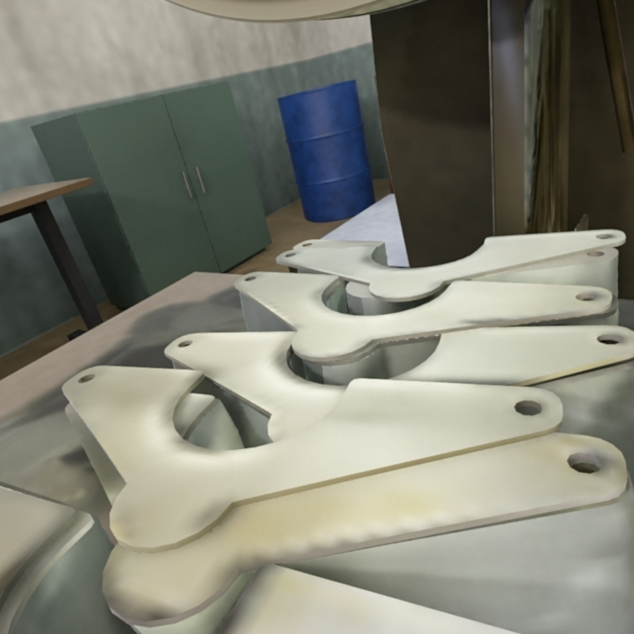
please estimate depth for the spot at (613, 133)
Close to 14.8in.
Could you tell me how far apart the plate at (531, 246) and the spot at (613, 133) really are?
Approximately 7.6in.
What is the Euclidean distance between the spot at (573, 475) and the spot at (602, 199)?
~14.0in
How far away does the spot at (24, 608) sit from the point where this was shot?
It's roughly 4.8in from the lens.
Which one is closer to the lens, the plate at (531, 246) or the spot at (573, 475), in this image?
It looks like the spot at (573, 475) is nearer.
